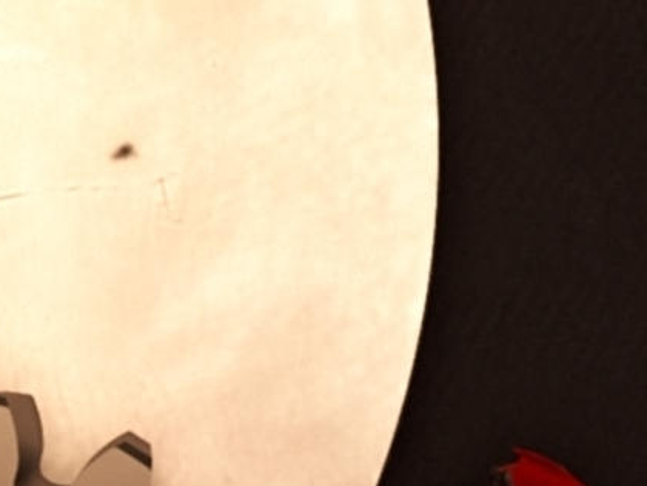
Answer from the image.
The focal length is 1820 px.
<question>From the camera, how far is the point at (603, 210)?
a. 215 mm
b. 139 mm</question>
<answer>b</answer>
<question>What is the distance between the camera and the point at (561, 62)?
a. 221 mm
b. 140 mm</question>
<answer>b</answer>
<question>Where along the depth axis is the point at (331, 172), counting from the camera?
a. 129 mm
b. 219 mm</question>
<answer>a</answer>
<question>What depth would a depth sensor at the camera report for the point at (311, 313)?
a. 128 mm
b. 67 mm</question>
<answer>a</answer>
